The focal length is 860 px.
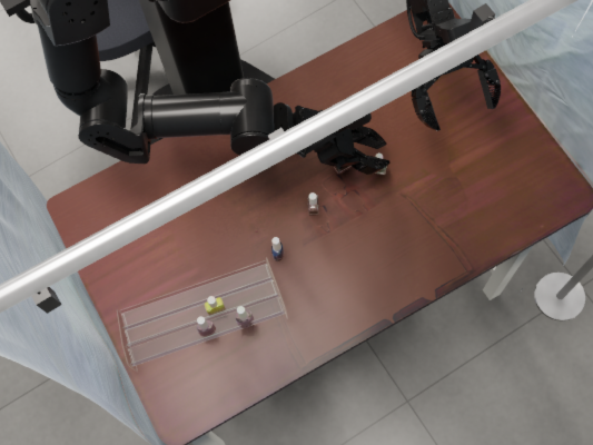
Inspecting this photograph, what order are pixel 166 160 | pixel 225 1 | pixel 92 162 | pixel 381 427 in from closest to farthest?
pixel 225 1, pixel 166 160, pixel 381 427, pixel 92 162

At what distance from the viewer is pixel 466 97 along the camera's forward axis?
1861mm

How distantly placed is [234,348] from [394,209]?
436 millimetres

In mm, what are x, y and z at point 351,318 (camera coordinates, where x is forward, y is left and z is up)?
(1706, -108, -191)

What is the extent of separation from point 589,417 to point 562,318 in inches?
10.88

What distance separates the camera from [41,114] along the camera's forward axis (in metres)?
2.733

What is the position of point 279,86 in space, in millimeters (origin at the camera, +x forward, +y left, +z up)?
(1891, 37, 301)

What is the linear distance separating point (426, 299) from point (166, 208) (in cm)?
110.4

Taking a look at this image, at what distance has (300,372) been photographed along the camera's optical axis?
1675 mm

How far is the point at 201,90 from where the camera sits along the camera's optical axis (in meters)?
1.982

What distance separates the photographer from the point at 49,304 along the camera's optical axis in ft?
2.325

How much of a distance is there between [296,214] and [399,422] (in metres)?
0.851

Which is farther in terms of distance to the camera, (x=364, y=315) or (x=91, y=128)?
(x=364, y=315)

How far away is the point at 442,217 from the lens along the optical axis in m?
1.770

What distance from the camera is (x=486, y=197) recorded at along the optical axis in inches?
70.10

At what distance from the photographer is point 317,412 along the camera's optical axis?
2376 mm

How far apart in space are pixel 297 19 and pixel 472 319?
112.5 centimetres

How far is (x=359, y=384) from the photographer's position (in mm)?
2396

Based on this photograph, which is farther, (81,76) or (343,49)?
(343,49)

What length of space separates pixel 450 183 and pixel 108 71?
2.434 ft

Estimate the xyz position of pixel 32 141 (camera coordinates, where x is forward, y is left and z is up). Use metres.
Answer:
(2.700, 0.833, 0.255)

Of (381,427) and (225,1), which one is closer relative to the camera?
(225,1)

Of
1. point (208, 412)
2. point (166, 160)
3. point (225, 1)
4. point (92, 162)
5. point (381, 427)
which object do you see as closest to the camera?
point (225, 1)
